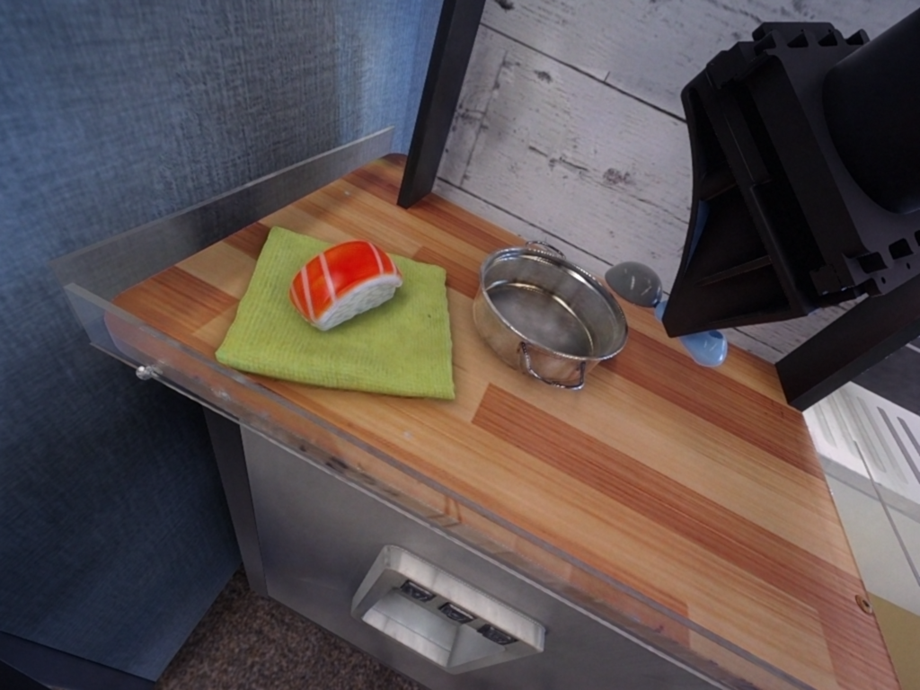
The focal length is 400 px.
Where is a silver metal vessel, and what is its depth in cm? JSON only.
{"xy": [572, 326], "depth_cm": 27.2}
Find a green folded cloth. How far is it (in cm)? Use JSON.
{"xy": [375, 343], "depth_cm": 19.8}
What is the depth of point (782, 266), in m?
0.146
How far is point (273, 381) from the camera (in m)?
0.177
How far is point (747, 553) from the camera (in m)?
0.194
